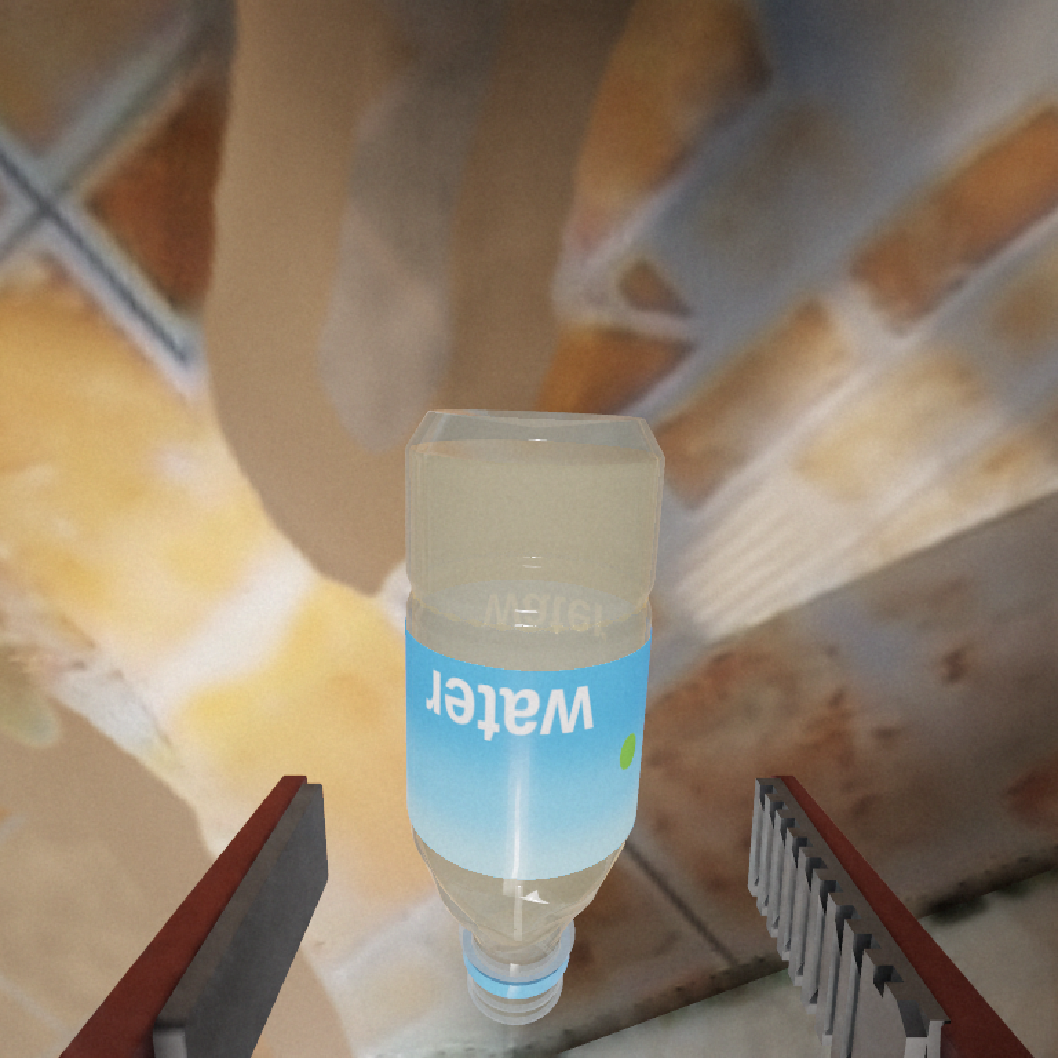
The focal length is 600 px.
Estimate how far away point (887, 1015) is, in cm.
6.2
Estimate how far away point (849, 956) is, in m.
0.069
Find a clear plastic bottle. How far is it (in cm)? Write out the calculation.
Location: (515, 861)
Endpoints: (406, 717), (644, 717)
Size in the image = 644 − 406 = 238 px
True size ≈ 5.3 cm
Depth = focal length × true size / size in the image = 600 × 5.3 / 238 = 13.4 cm
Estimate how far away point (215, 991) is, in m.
0.065
